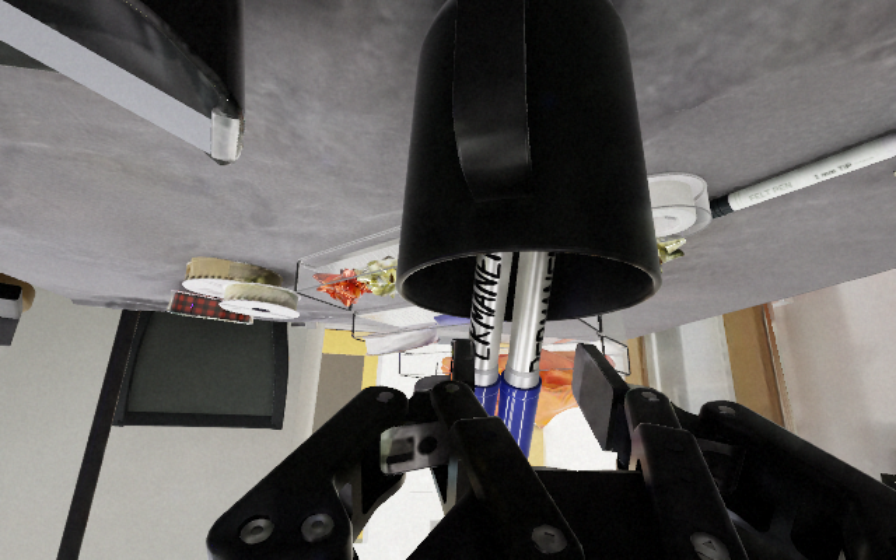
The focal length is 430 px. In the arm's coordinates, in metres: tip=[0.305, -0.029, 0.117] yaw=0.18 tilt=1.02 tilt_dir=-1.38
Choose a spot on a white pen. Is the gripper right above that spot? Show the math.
White pen: pixel (836, 167)
Spot straight below the gripper: (521, 322)
Offset right in the picture ≈ 0.175 m
Offset up in the picture ≈ -0.025 m, ignoring height (the point only appears above the landing spot because of the viewpoint)
Picture right, in the arm's axes = (cos(yaw), sin(yaw)) = (cos(0.18), sin(0.18)) = (0.984, 0.179)
Picture up, in the arm's axes = (-sin(yaw), cos(yaw)) = (-0.179, 0.984)
Move = offset right · picture right + offset up · picture up = 0.175 · (0.984, 0.179) + (-0.025) · (-0.179, 0.984) = (0.177, 0.007) m
Target = tip + move = (0.305, -0.029) + (0.177, 0.007) = (0.482, -0.022) m
Length of the move = √(0.177² + 0.007²) = 0.177 m
Lined up (within 0.02 m)? 0.177 ≥ 0.02, so no
